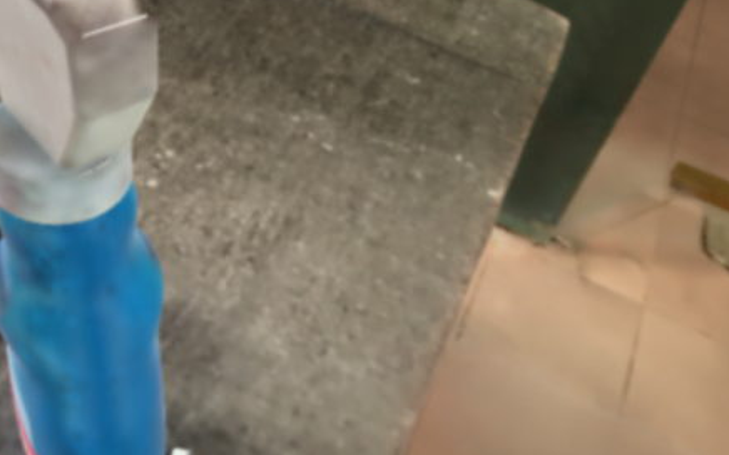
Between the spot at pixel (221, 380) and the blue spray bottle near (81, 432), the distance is 14.6 cm.
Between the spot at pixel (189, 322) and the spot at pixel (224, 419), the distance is 5.5 cm.
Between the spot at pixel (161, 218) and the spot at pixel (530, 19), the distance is 34.6 cm.
